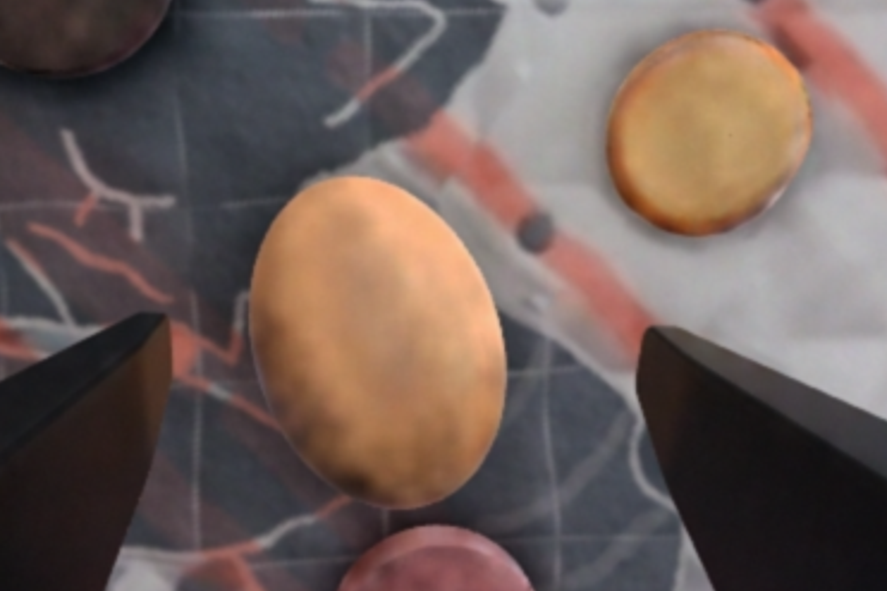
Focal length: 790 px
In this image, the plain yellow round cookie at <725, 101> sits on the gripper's right.
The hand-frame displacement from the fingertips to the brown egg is 1 millimetre to the right, 9 millimetres down and 7 millimetres forward.
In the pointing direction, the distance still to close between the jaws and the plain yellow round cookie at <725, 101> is 58 millimetres.
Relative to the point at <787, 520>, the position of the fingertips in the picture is higher.
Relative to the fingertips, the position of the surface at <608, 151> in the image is higher.
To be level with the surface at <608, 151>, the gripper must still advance 60 millimetres.
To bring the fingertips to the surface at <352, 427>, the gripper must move 7 millimetres to the left, 16 millimetres down and 6 millimetres forward.
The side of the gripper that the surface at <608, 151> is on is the right.
